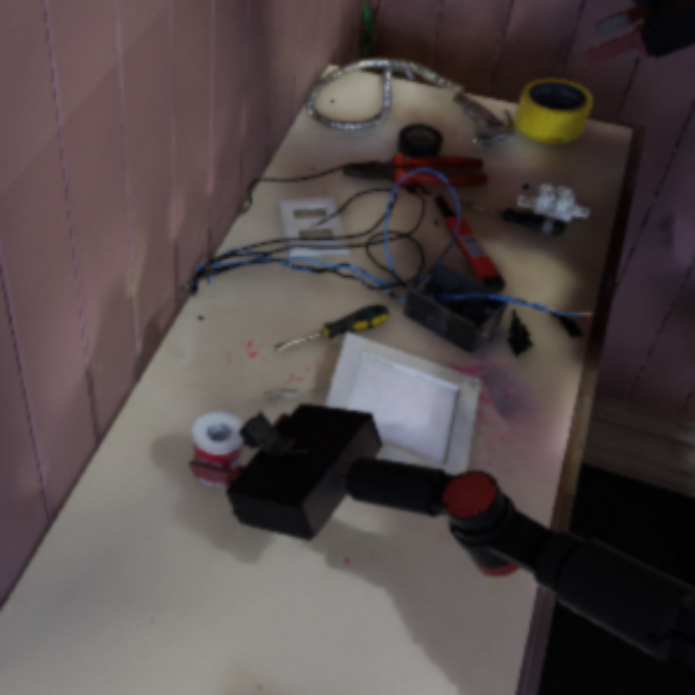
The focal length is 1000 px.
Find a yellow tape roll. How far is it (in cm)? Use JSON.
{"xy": [560, 113], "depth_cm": 146.0}
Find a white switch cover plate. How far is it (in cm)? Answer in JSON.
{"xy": [285, 218], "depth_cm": 136.5}
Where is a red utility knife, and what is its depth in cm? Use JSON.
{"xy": [469, 243], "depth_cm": 132.3}
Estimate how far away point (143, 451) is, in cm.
111.3
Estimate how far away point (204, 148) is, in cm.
116.2
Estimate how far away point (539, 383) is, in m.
1.185
